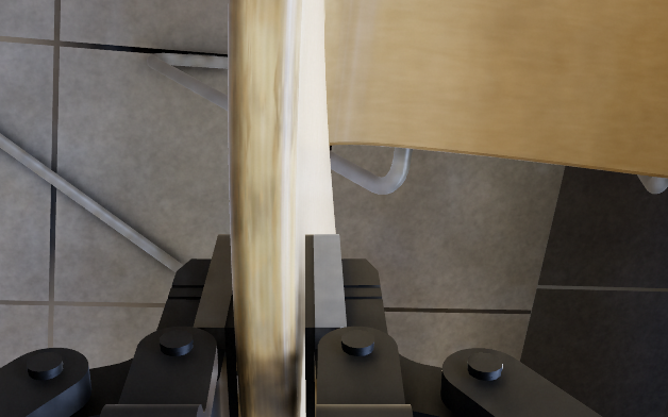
Between the point at <53, 407> and the point at <315, 359>, how far is it?
(A) 1.6 inches
(B) 2.7 inches
(C) 4.6 inches
Answer:
(A) 1.6 inches
Checking: how far is the point at <540, 222> from the point at <348, 1>?
(A) 55.2 inches
(B) 5.8 inches
(C) 12.3 inches
(D) 26.1 inches
Answer:
(D) 26.1 inches
Could you estimate how far the point at <540, 222> is from the camera?
(A) 26.3 inches
(B) 44.1 inches
Answer:
(B) 44.1 inches
Tell me if the point at <348, 1> is nearer to the camera than 10 inches.
(A) Yes
(B) No
Answer:
(B) No
Which lies at the greater depth: the point at <256, 101> or the point at <315, 359>?
(A) the point at <315, 359>
(B) the point at <256, 101>
Answer:
(A) the point at <315, 359>
How far is the point at <574, 355> to the point at <437, 132>?
(A) 17.9 inches
(B) 28.6 inches
Answer:
(B) 28.6 inches
what depth is the point at <53, 407> at
(A) 2.4 inches
(B) 9.7 inches
(C) 4.9 inches
Answer:
(C) 4.9 inches
Estimate how far from the lens the point at <437, 132> is.
(A) 22.5 inches
(B) 98.2 inches
(C) 47.0 inches
Answer:
(A) 22.5 inches
